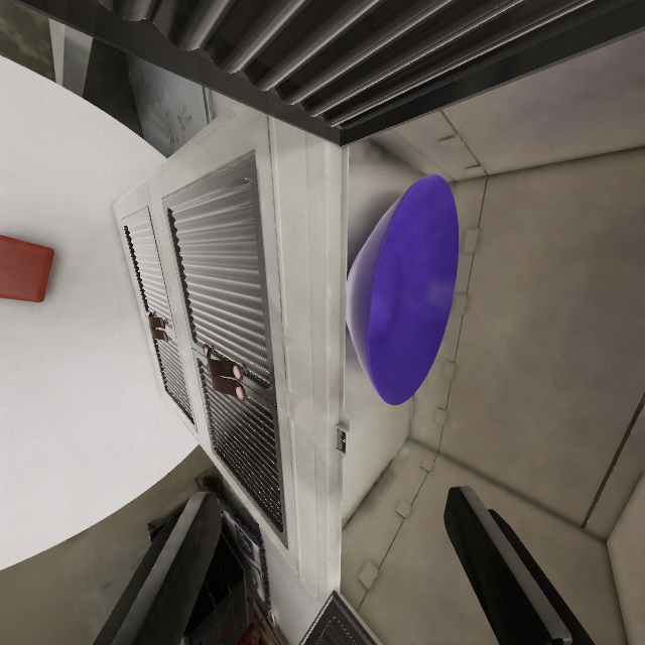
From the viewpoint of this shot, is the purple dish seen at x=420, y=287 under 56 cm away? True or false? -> True
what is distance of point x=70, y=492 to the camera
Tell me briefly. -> Estimated at 50.4 cm.
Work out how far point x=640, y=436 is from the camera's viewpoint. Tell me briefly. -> Roughly 25.2 cm.
